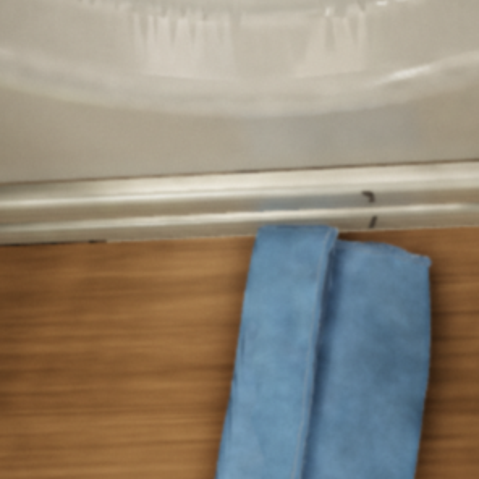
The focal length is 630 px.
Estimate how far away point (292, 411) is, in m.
0.220
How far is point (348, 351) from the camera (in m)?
0.230
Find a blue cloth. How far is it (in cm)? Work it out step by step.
Location: (358, 316)
Endpoints: (236, 355), (426, 386)
Apparent size = √((426 - 236)² + (386 - 355)²) = 193 px
True size ≈ 7.1 cm
Depth = focal length · true size / apparent size = 630 · 7.1 / 193 = 23.2 cm
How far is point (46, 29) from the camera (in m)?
0.168
